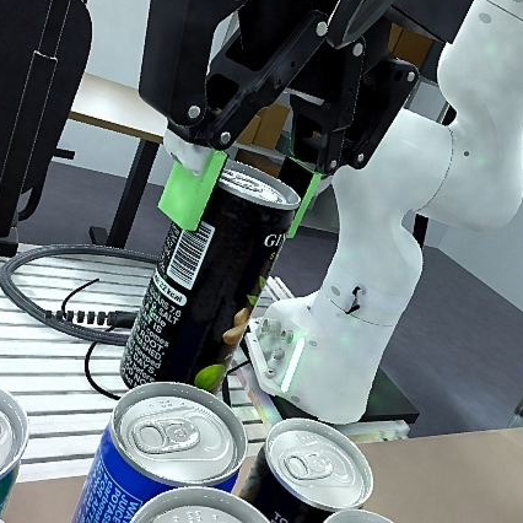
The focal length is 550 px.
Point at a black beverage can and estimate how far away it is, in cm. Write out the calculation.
Position in the image: (201, 269)
Opposite edges: (157, 264), (255, 306)
Apparent size = √((255 − 157)² + (306 − 264)²) = 107 px
Actual size ≈ 4.9 cm
Depth = focal length × actual size ÷ apparent size = 550 × 4.9 ÷ 107 = 25.2 cm
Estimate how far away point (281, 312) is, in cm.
76.0
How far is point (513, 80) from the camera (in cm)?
55.6
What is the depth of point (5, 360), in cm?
59.0
